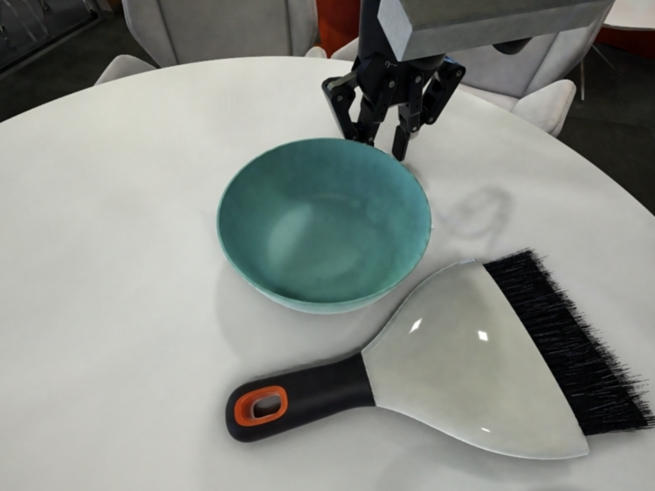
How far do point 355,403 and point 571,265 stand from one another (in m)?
0.25

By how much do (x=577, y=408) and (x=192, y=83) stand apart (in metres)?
0.59

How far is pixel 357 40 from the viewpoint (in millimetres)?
848

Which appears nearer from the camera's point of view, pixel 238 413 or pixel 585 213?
pixel 238 413

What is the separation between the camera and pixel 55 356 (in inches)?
9.49

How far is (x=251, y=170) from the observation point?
0.883 feet

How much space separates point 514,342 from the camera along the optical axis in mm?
213

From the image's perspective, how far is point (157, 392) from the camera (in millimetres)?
226

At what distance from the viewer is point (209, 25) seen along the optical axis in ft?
3.06

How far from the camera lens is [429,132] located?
0.40 metres

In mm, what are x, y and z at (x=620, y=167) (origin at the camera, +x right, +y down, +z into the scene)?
(1407, -375, 1416)

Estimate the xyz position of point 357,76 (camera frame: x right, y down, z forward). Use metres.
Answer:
(0.026, -0.145, 0.252)

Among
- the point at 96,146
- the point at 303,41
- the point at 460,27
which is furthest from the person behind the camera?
the point at 303,41

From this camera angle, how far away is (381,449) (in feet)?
0.68

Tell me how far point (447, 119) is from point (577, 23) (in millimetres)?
237

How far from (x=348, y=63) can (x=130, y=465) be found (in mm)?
571

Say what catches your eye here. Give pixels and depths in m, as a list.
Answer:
- white dustpan brush (523, 367): 0.204 m
- teal bowl (340, 255): 0.287 m

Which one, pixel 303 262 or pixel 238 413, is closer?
pixel 238 413
